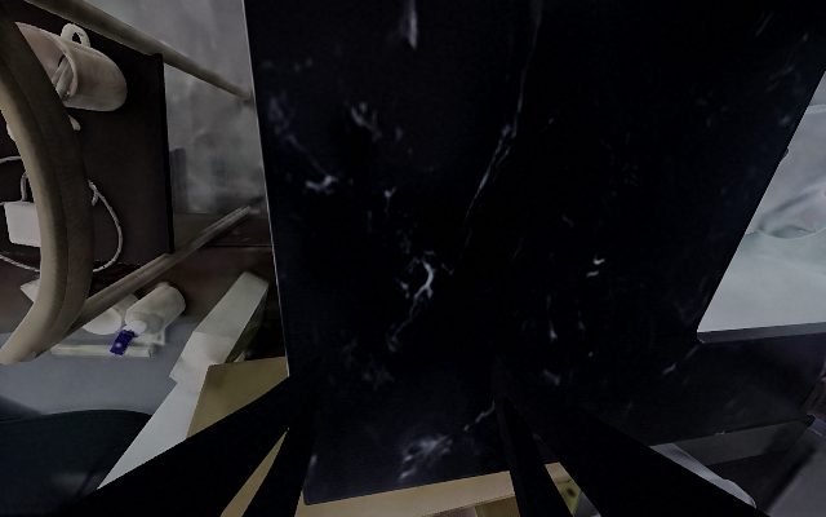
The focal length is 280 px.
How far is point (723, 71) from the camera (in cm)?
14.3
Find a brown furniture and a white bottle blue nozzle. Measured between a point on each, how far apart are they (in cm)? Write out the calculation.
Brown furniture: at (49, 141), depth ≈ 23.6 cm
White bottle blue nozzle: at (164, 301), depth ≈ 61.4 cm
Difference in the image plane ≈ 30.4 cm
Depth difference = 61.4 − 23.6 = 37.8 cm
Straight-line distance = √(difference in the image plane² + depth difference²) = √(30.4² + 37.8²) = 48.5 cm
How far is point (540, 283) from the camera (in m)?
0.170
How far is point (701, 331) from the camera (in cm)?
23.8
